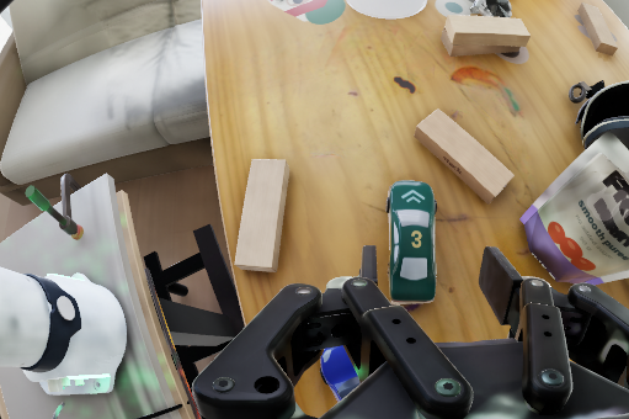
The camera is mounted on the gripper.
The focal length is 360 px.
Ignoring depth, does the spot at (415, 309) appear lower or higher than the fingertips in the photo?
Lower.
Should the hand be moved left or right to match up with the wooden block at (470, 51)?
Right.
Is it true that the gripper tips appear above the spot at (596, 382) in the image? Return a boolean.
True.
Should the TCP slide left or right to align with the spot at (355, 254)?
Left.
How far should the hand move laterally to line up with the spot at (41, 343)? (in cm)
37.5 centimeters left.
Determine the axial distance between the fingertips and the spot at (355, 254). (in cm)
5.6 centimeters.
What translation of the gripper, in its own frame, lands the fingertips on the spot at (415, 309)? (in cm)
0.1 centimeters right, then 5.1 centimeters down, then 3.5 centimeters forward.
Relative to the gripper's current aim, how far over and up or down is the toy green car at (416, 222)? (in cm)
0.3 centimeters left, then 0.8 centimeters up.
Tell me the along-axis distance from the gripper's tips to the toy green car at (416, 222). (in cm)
3.5 centimeters.
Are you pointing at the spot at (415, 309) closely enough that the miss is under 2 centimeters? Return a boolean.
False
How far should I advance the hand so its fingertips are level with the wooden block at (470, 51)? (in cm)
16.7 centimeters.
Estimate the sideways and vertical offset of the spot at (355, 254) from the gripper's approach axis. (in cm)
3.8 centimeters left, then 2.2 centimeters down.
